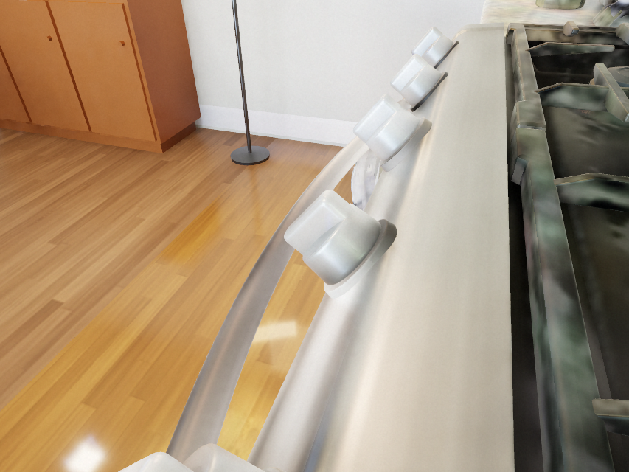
1. Camera-to-pixel (586, 421) range?
The range from the camera to pixel (586, 421) is 4.9 in.
2. What's the depth to the stove grate at (620, 105)?
The depth of the stove grate at (620, 105) is 11.7 in.
3. Could you estimate how much farther pixel (329, 181) is from the camera than pixel (283, 240)?
The distance from the camera to pixel (329, 181) exceeds that to pixel (283, 240) by 3.6 in.
4. Need depth of the oven door handle at (219, 392) from the camera.
The depth at the oven door handle at (219, 392) is 9.4 in.
5. How far off is the stove knob at (428, 47) from whoever took this picture?
The depth at the stove knob at (428, 47) is 21.1 in.
6. Which one is more in the foreground, pixel (540, 269) or pixel (557, 321)?
Looking at pixel (540, 269) and pixel (557, 321), the camera sits closer to pixel (557, 321).
7. Measure the stove knob at (428, 47) to the oven door handle at (219, 392), straight line.
The distance separating the stove knob at (428, 47) and the oven door handle at (219, 392) is roughly 19.0 in.
